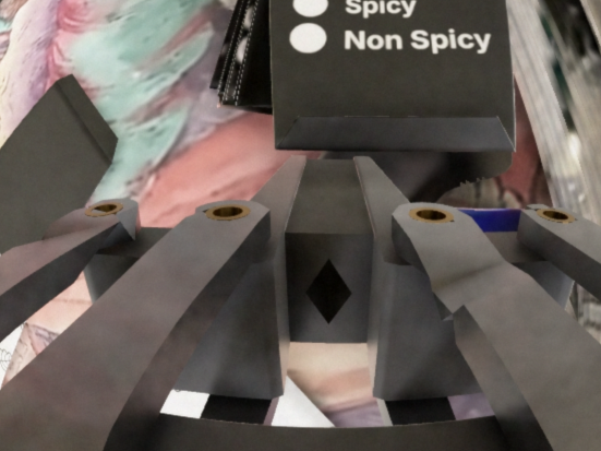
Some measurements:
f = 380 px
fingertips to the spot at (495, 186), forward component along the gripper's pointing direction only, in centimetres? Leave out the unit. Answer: 2.3
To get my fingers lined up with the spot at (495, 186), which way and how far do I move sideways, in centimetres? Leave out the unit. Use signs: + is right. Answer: +6.2
